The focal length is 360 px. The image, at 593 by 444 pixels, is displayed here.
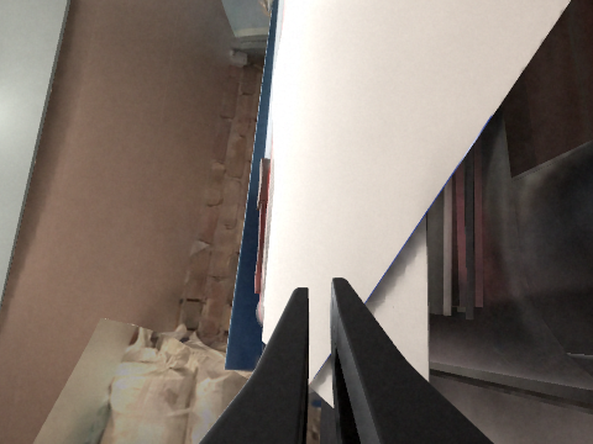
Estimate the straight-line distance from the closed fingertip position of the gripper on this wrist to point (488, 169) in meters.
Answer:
0.076

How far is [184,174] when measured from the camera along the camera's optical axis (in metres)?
1.762

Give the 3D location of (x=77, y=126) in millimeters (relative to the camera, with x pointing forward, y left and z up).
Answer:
(1680, 996, 436)

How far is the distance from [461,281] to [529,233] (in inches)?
0.92

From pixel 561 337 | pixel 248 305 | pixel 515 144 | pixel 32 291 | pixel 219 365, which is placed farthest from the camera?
pixel 32 291

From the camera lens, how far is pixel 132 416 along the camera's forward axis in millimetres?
991

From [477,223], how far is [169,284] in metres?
1.626

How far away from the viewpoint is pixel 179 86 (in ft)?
6.032

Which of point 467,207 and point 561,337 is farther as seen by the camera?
point 467,207

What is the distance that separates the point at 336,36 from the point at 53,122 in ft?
6.072

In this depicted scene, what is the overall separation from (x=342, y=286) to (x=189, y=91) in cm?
197.2

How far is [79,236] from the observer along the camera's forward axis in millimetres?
1595

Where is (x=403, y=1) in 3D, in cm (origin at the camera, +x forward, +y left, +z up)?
(13.0, -3.8, 7.9)

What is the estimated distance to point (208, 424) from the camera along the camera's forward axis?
1.030 m

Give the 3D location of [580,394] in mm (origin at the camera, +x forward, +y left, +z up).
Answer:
(830, -660, -401)

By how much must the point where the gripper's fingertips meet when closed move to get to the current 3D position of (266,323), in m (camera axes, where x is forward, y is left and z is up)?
(0.286, 0.036, -0.085)

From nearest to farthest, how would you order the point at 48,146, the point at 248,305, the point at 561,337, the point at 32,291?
the point at 561,337 → the point at 248,305 → the point at 32,291 → the point at 48,146

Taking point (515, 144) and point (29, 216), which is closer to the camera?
point (515, 144)

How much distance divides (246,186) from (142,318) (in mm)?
757

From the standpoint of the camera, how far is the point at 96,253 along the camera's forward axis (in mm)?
1592

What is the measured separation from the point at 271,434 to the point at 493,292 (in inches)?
3.81

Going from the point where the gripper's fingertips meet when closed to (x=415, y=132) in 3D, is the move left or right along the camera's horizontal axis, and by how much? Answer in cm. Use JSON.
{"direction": "right", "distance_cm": 3.1}

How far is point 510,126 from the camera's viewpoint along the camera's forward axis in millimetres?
218

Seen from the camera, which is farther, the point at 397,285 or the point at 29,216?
the point at 29,216

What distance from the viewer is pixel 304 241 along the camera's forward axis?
23.9 centimetres

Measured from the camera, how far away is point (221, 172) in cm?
181.0

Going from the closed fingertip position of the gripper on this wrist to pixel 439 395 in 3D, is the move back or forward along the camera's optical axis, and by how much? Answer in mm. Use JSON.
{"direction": "back", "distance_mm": 44}
